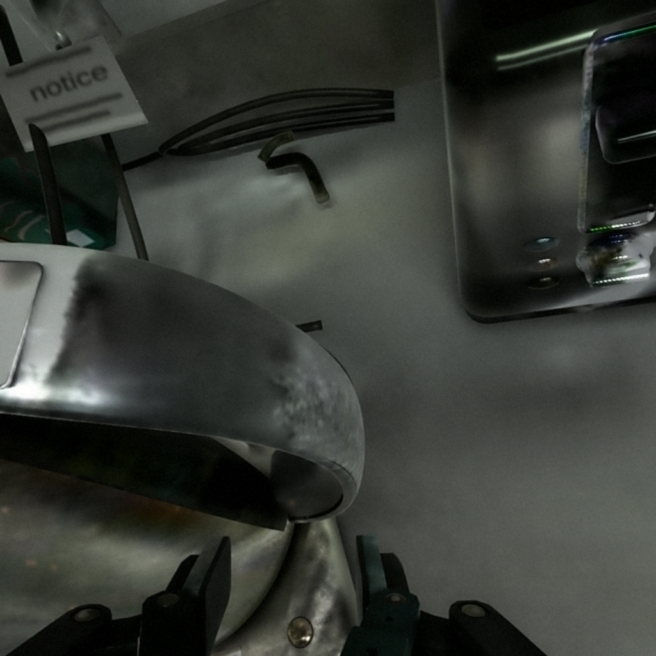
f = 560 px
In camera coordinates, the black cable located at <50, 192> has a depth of 12.8 inches.
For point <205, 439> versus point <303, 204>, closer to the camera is point <205, 439>.
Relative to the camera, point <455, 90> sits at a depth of 7.4 inches.
